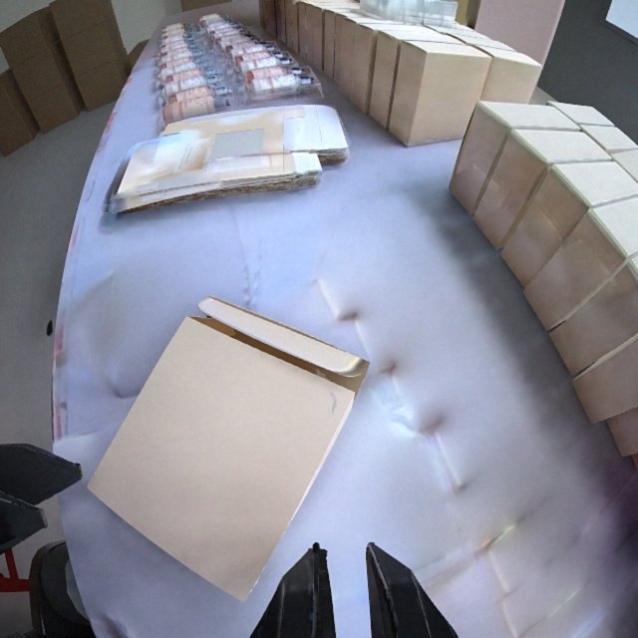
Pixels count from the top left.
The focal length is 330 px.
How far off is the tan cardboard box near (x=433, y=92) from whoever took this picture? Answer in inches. About 9.5 inches from the camera.
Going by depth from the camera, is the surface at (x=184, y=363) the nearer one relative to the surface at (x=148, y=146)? yes
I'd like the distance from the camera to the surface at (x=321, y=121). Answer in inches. It's about 10.6 inches away.
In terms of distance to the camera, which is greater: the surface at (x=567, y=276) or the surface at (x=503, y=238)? That would be the surface at (x=503, y=238).
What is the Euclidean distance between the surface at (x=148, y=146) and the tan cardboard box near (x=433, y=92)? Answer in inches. 10.8 inches or so.
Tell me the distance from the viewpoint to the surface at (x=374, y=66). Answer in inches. The camera is 10.8 inches from the surface at (x=374, y=66).
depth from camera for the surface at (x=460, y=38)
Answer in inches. Its depth is about 9.6 inches.
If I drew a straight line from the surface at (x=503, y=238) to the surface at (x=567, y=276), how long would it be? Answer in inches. Around 2.6 inches, point to point.
